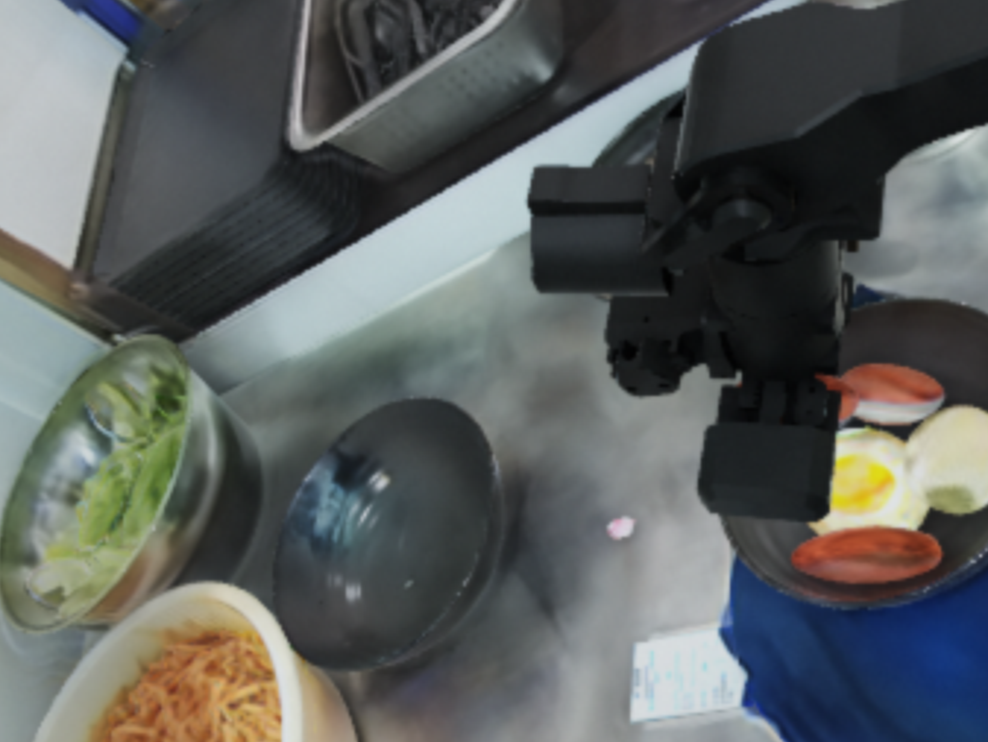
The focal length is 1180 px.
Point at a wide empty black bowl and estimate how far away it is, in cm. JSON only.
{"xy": [341, 558], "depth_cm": 103.0}
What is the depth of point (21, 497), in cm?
125.1
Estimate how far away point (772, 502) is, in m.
0.560
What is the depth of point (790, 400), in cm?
59.0
